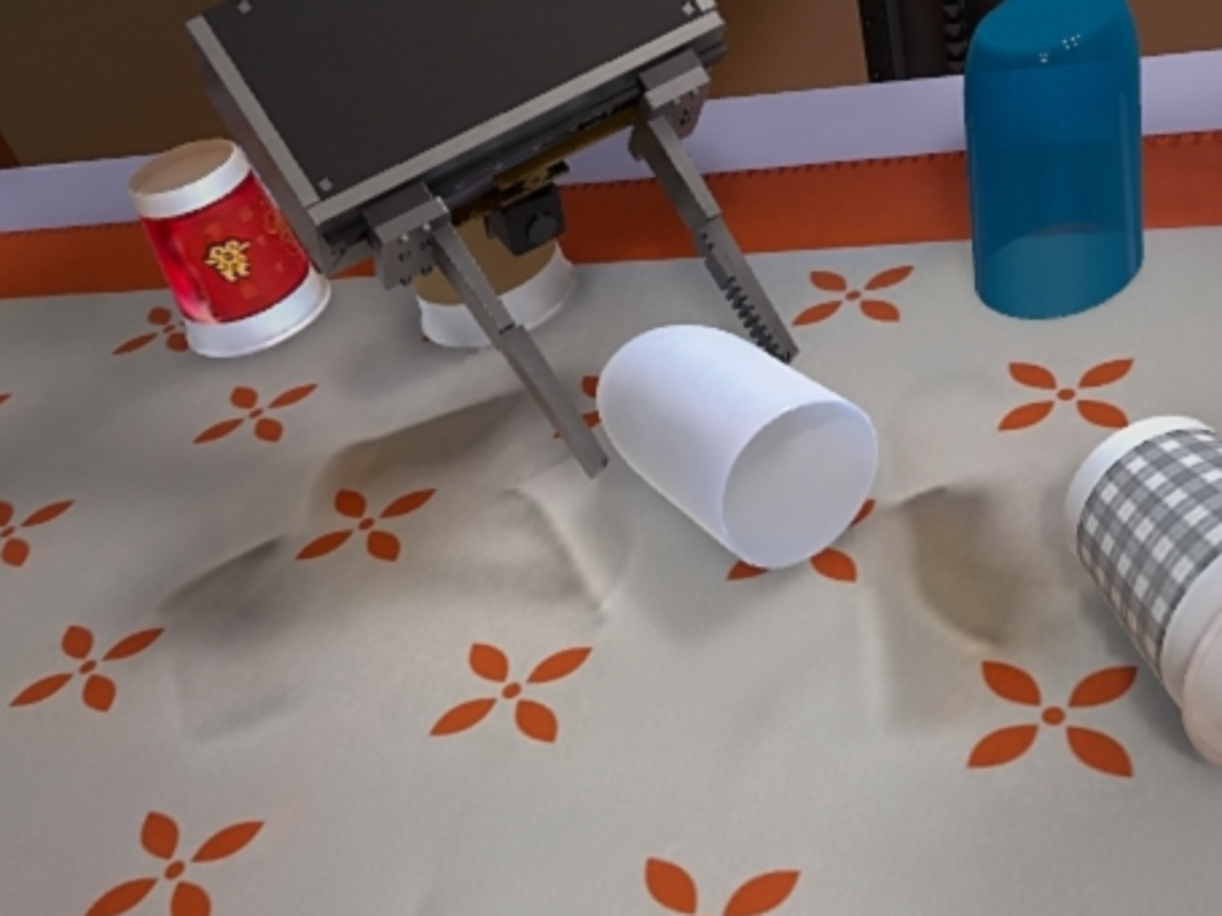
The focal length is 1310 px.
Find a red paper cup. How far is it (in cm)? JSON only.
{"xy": [259, 296], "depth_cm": 61.6}
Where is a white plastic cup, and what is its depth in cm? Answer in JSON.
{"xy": [774, 463], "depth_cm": 47.9}
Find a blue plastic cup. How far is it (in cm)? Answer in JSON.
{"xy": [1081, 245], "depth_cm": 49.1}
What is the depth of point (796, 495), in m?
0.467
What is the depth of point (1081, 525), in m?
0.380
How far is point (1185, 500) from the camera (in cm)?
34.4
